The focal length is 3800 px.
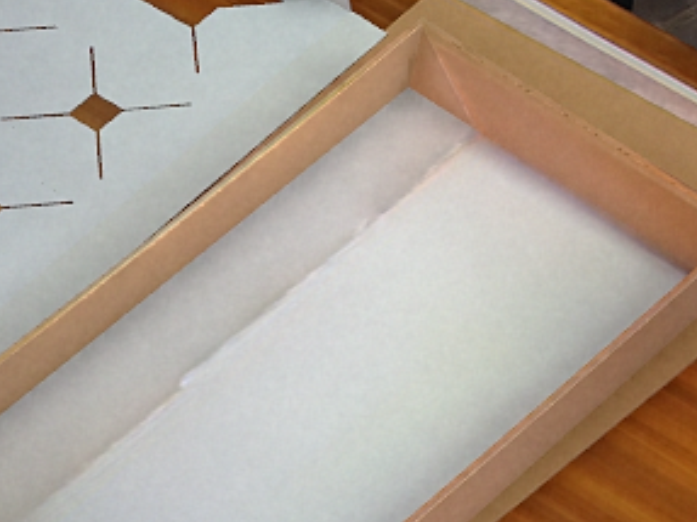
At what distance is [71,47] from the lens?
2445mm

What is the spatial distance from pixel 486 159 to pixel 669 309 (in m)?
0.203

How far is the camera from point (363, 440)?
220.7 cm

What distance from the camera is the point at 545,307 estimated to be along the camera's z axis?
2276 millimetres

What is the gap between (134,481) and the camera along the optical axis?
2.189 metres

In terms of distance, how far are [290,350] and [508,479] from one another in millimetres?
165

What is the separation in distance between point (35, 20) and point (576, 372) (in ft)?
1.629

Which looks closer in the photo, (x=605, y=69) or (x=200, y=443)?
(x=200, y=443)

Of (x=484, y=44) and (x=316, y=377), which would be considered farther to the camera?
(x=484, y=44)

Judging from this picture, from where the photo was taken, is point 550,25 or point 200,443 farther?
point 550,25

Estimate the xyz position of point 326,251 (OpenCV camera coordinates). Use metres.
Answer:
(-0.013, -0.006, 2.310)

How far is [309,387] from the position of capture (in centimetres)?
223.6

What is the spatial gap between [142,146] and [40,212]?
83mm

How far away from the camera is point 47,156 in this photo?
2.377 metres

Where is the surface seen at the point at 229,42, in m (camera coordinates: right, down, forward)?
(-0.077, -0.141, 2.445)

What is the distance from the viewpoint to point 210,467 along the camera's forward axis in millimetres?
2195

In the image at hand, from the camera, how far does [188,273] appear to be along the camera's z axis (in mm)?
2299
